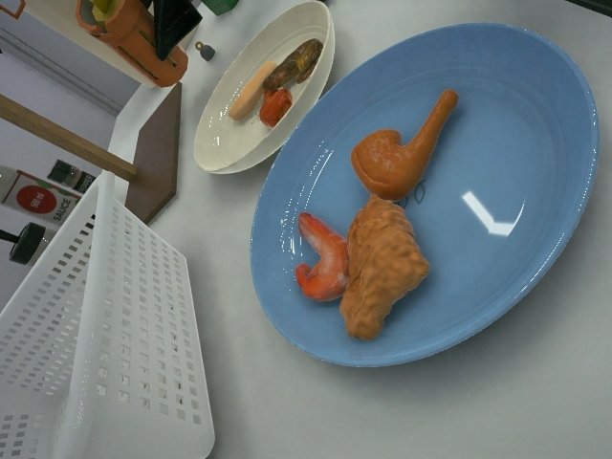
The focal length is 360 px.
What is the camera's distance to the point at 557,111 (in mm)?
161

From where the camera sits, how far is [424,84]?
0.773 feet

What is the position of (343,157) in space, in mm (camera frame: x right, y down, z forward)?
(28, -54, 267)

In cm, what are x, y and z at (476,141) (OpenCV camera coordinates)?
(9.3, -4.8, 19.6)

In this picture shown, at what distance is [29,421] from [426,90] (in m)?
0.540

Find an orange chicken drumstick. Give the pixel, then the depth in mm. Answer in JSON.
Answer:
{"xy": [398, 173], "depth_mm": 202}

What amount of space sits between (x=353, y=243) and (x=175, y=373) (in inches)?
8.16

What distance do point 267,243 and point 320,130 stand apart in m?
0.097

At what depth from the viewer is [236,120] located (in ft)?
1.412

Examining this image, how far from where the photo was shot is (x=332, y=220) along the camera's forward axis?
247 mm

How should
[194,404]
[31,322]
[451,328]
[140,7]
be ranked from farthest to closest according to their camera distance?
[140,7] > [31,322] > [194,404] > [451,328]

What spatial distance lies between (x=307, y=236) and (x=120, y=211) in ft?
0.589

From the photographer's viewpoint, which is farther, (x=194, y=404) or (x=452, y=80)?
(x=194, y=404)

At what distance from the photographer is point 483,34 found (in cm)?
19.3

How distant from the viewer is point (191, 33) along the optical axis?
0.795 meters

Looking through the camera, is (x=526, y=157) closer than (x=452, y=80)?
Yes

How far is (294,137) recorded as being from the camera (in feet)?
0.909

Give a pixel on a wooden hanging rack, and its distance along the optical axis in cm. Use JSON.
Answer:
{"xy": [159, 139], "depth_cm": 61.2}

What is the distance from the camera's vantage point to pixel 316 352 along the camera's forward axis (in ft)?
0.576

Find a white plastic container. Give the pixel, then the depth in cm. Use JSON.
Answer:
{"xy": [78, 408], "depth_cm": 15.4}

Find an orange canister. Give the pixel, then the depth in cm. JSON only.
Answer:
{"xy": [124, 47], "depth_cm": 45.7}
